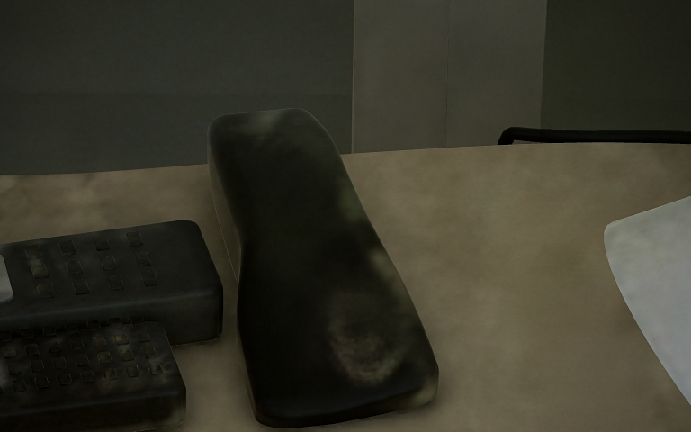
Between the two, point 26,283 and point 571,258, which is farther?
point 571,258

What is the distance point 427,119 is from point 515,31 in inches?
3.17

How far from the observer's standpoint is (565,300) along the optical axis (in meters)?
1.063

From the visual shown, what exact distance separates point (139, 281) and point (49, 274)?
0.033m

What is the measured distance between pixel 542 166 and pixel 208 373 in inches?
7.59

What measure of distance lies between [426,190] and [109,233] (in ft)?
0.471

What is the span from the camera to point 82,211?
1103mm

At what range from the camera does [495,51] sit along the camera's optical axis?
1.668 metres

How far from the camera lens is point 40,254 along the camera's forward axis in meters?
1.031

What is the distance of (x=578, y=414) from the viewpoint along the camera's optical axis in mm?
1006

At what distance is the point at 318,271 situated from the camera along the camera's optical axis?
1.023m

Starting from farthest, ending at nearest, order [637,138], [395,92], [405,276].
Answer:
[395,92] → [637,138] → [405,276]

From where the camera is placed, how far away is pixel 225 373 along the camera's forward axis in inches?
40.15

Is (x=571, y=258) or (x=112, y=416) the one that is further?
(x=571, y=258)

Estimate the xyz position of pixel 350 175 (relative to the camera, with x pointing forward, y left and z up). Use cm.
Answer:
(112.9, -0.2, 1.6)

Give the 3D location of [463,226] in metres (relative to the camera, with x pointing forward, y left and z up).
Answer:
(1.102, -0.047, -0.004)

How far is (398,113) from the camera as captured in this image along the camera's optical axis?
169.4cm
